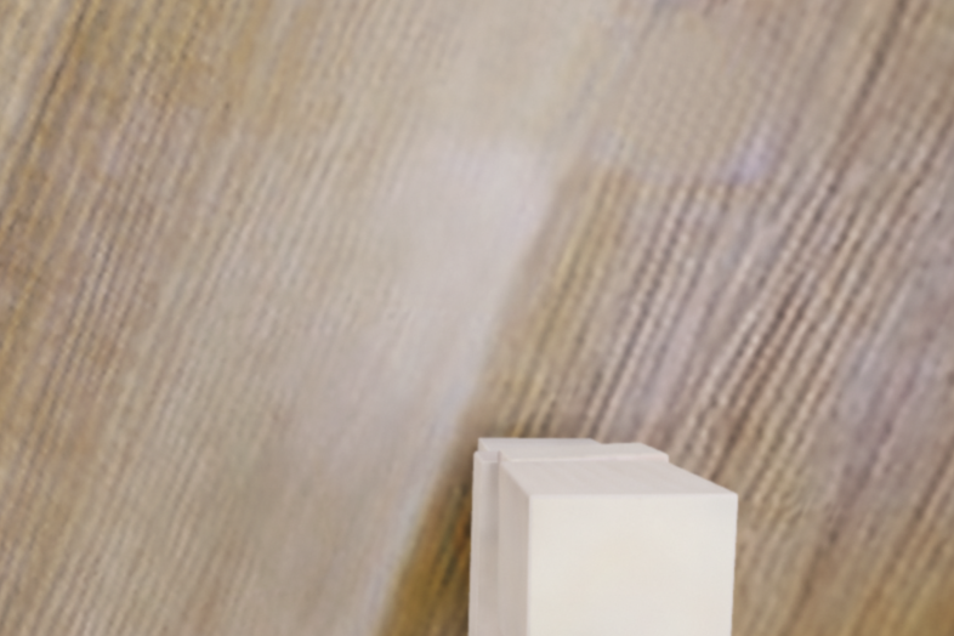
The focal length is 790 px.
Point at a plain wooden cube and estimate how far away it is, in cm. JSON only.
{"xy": [588, 534], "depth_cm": 11.0}
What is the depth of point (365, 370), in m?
0.199
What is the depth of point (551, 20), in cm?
19.0
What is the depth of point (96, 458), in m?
0.201
